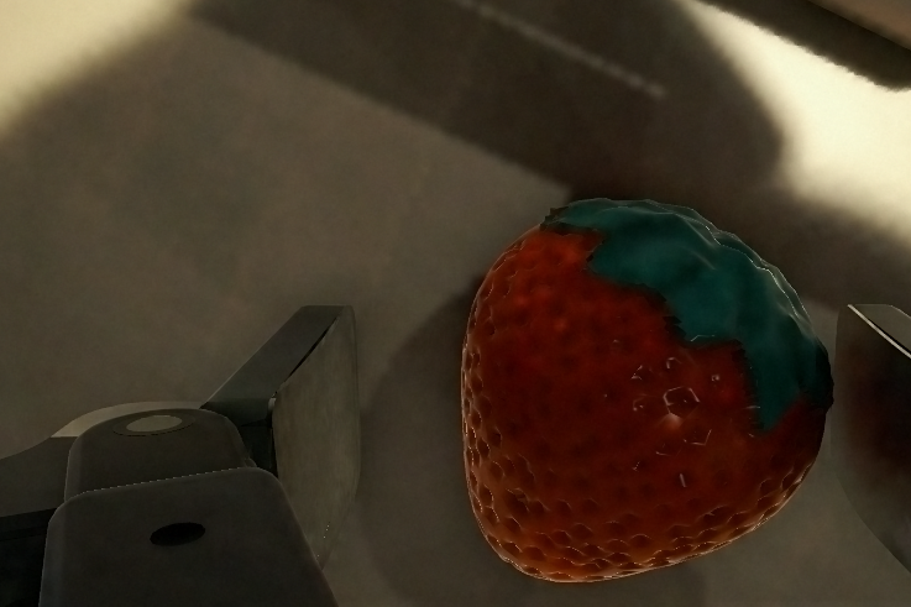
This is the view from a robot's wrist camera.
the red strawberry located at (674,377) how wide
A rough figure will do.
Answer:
~4 cm
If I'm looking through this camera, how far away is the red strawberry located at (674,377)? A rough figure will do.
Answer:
~10 cm
